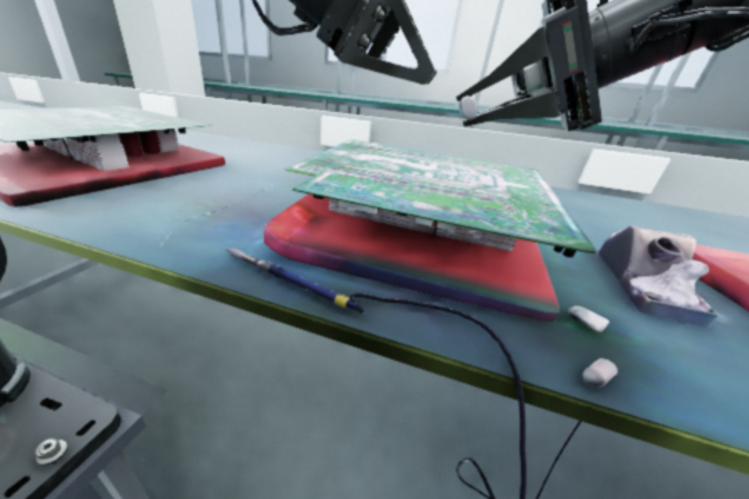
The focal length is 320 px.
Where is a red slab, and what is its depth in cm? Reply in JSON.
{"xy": [362, 255], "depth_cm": 39.2}
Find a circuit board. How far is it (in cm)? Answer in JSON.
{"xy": [101, 130], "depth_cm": 57.1}
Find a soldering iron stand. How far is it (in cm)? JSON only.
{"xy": [628, 252], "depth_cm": 41.3}
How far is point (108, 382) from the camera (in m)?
0.54
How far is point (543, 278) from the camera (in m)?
0.39
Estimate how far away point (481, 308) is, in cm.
34.9
